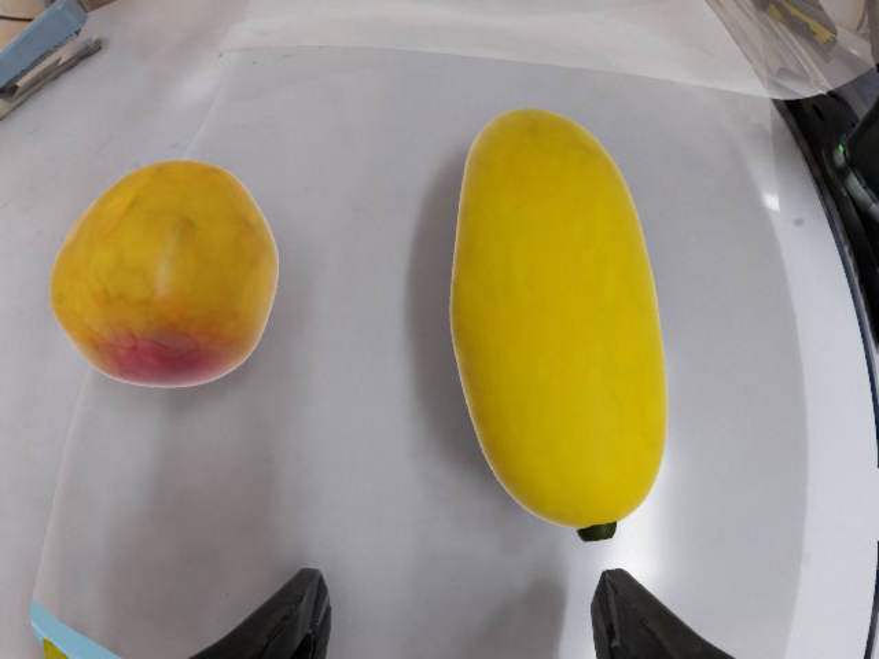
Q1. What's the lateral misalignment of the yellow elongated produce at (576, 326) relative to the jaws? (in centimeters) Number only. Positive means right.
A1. 2.1

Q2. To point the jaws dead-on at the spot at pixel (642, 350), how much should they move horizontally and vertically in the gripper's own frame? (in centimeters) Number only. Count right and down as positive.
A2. (3.6, -5.6)

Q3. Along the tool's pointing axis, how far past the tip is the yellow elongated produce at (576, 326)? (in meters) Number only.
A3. 0.017

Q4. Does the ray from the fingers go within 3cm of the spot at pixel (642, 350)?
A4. No

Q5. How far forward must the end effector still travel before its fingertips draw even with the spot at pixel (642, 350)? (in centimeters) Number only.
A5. 1.7

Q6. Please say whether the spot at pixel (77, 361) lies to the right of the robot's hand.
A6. No

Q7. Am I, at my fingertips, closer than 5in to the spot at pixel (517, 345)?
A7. Yes

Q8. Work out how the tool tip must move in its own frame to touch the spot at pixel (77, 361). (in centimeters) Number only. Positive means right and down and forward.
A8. (-15.0, -3.4, 5.0)

